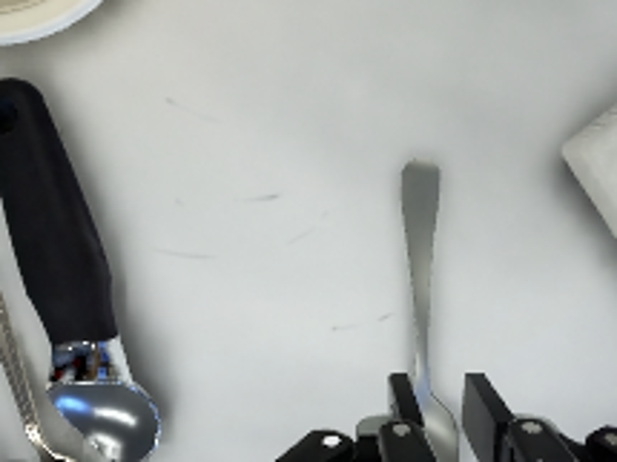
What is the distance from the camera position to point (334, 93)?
0.733ft

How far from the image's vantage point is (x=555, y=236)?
0.22 metres

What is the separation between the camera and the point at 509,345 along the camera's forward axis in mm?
228

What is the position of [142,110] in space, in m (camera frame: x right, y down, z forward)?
(-0.073, -0.051, 0.232)

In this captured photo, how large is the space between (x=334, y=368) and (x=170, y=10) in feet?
0.59

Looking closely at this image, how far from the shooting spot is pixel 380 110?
22.2 centimetres

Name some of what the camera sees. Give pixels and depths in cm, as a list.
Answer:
- silver spoon [423,179]: 22.0 cm

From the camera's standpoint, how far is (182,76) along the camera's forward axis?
228mm

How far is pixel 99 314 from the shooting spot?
221 millimetres

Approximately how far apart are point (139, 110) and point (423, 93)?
0.419 feet

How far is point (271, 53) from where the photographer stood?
0.735 feet

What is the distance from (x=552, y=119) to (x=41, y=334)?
10.53 inches

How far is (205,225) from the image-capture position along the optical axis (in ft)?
0.77

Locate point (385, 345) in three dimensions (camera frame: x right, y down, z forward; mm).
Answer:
(40, 60, 233)

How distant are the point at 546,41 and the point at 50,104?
0.22m
